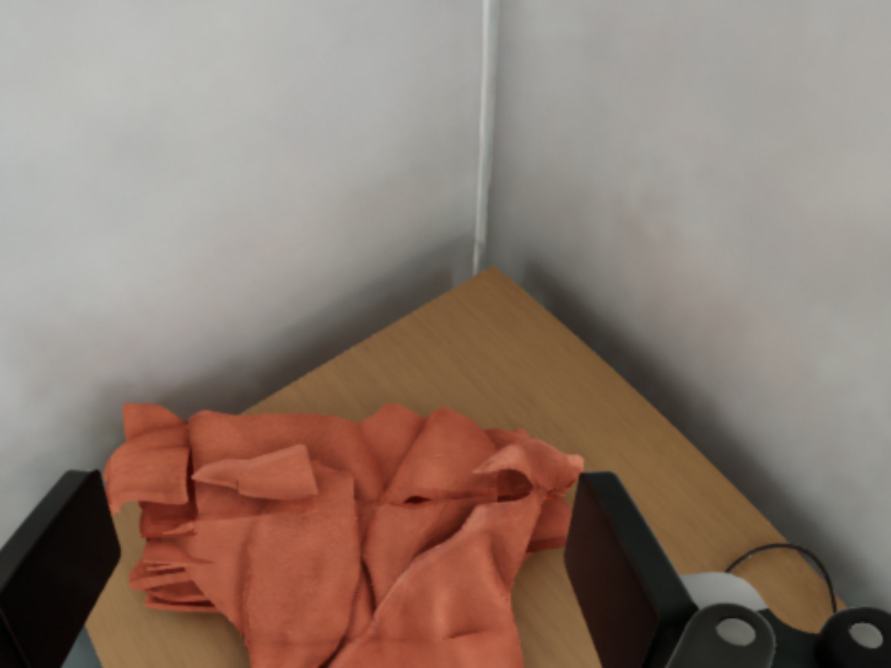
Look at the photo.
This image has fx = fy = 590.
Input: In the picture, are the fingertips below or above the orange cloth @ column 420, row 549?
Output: above
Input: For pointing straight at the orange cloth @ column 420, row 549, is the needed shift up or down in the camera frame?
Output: down
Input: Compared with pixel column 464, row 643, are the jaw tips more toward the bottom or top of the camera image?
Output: top
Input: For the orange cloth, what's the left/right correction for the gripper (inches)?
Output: right 1.1 inches
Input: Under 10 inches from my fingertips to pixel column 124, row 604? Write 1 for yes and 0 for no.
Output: 0
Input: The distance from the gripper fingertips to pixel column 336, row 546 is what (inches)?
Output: 8.7 inches
